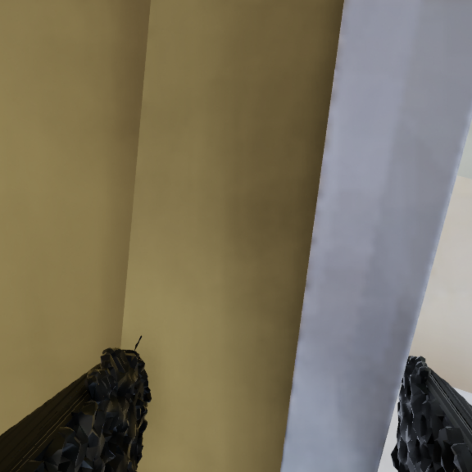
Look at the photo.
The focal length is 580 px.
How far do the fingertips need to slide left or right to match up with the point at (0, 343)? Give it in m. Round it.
left 0.09 m

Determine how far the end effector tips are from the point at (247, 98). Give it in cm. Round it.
approx. 5 cm

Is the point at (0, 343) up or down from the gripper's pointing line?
down

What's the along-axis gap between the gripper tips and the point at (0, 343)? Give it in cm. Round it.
approx. 6 cm

